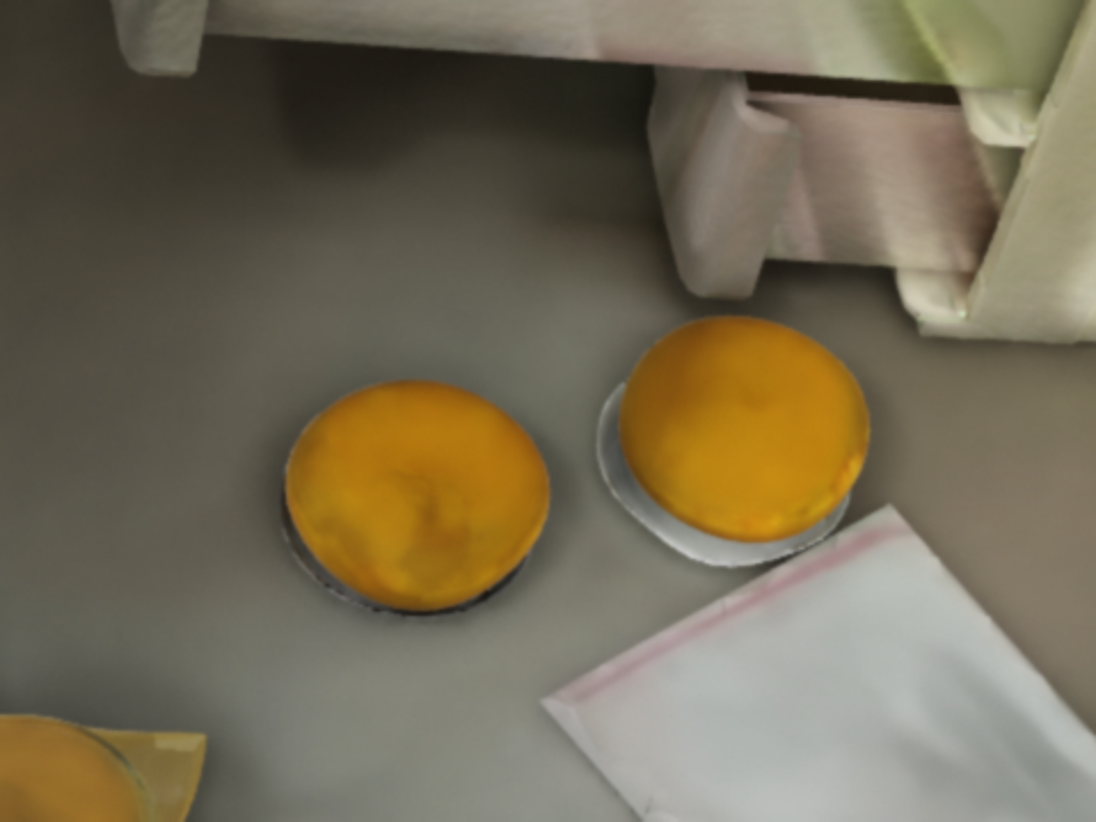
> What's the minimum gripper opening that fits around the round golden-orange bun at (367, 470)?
9 cm
